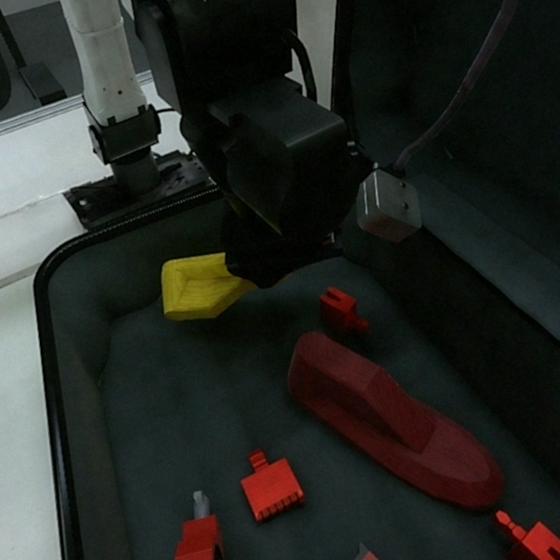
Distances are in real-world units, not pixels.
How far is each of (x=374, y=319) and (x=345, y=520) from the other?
201 mm

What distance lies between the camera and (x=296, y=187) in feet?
0.761

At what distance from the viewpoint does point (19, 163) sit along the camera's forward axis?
77.5 centimetres

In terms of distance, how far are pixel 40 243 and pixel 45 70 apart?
91.3 cm

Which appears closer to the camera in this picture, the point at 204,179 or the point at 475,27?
the point at 475,27

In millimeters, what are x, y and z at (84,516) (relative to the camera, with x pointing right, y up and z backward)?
(-127, -153, -295)

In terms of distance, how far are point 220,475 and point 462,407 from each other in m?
0.221

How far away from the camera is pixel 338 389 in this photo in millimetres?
381

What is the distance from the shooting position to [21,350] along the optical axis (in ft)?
1.688

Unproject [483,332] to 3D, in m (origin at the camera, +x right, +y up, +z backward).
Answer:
(0.164, -0.042, -0.381)

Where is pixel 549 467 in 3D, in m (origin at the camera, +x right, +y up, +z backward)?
(0.207, -0.144, -0.370)

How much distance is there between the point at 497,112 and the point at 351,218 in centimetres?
16.9

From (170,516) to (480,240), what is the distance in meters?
0.337

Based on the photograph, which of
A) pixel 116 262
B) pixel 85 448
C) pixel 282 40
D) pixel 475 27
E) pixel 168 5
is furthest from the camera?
pixel 116 262

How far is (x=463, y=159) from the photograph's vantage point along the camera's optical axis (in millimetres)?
452

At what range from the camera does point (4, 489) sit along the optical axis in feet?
1.350

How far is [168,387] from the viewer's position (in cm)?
45.7

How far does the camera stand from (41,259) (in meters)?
0.600

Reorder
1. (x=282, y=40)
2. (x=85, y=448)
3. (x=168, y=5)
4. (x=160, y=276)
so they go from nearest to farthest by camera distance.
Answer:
1. (x=168, y=5)
2. (x=282, y=40)
3. (x=85, y=448)
4. (x=160, y=276)

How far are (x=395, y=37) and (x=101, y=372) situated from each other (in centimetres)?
44.3

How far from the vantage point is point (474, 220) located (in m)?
0.389

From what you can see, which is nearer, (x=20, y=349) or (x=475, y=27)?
(x=475, y=27)

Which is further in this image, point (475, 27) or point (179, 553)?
point (475, 27)
